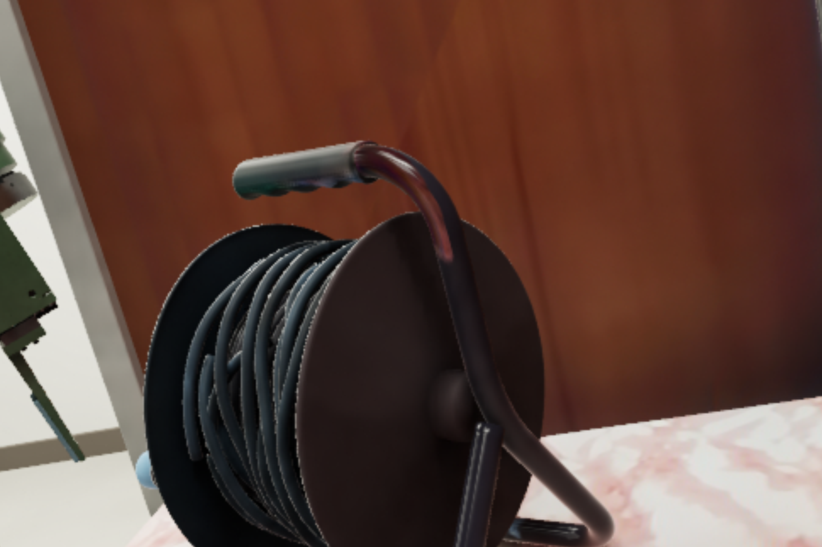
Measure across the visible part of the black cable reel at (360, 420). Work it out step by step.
Real size ≈ 25.9 cm
Endpoints: (173, 519), (538, 327)
Apparent size = √((538 − 173)² + (519 − 327)²) = 412 px
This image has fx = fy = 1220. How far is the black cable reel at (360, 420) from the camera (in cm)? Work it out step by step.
Depth = focal length × real size / apparent size = 1220 × 25.9 / 412 = 76.7 cm
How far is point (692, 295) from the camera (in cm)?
107.5
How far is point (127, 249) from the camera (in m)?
1.14
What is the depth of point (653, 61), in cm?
100.6
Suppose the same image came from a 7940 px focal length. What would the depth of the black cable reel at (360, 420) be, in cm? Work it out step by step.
Depth = focal length × real size / apparent size = 7940 × 25.9 / 412 = 499.1 cm
